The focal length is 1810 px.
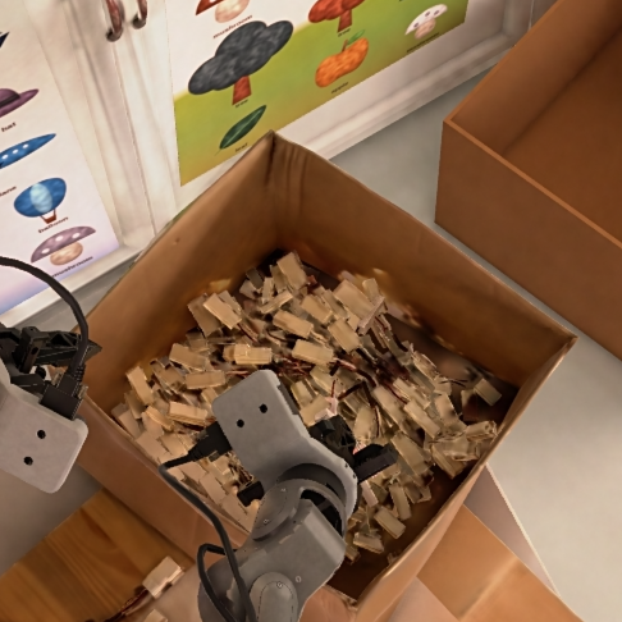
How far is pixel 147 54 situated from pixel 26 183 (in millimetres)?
215

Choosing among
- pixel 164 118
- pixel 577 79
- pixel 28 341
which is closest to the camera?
pixel 28 341

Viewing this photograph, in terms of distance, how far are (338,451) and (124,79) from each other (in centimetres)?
87.1

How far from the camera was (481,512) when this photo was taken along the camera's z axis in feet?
4.707

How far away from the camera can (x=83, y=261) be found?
2.318m

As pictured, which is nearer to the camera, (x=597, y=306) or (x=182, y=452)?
(x=182, y=452)

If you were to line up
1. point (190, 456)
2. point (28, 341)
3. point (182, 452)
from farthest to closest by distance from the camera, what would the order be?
point (182, 452) > point (190, 456) > point (28, 341)

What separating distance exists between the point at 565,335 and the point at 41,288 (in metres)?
1.143

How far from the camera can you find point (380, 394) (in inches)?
53.98

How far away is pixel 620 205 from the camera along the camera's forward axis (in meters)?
2.460

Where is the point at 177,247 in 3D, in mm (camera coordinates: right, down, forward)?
(-101, -48, 1358)

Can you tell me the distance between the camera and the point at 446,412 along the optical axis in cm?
140.1

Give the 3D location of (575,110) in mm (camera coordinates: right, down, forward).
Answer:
(367, -278, 2522)

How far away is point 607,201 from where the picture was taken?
8.081ft

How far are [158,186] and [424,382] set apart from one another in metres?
0.903

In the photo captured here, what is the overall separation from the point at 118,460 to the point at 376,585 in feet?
0.832

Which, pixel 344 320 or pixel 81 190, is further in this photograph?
pixel 81 190

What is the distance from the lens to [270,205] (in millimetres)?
1453

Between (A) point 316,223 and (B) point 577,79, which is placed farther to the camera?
(B) point 577,79

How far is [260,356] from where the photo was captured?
137.7 centimetres

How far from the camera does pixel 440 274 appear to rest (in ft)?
4.483

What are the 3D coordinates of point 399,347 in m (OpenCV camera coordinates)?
(0.069, 0.028, 1.404)

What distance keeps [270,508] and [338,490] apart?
0.067 metres
